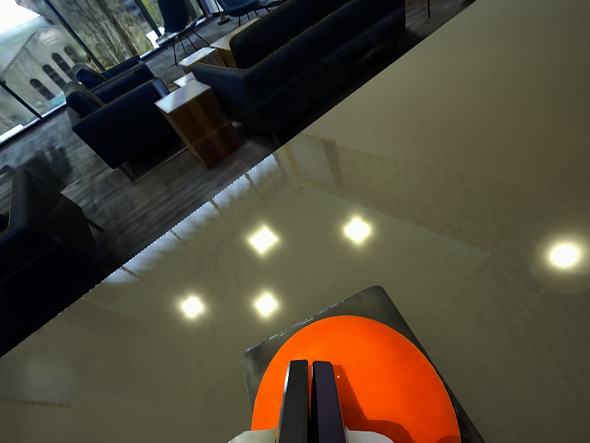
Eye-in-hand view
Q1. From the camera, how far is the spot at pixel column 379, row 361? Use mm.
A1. 100 millimetres

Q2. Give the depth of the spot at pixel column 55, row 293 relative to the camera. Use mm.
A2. 1476 millimetres

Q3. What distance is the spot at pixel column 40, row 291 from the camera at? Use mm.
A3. 1430 millimetres

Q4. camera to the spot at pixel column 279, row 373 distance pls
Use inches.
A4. 4.4 inches

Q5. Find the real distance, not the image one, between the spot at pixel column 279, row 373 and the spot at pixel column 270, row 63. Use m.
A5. 1.886 metres

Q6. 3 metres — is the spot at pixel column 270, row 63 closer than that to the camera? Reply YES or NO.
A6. YES

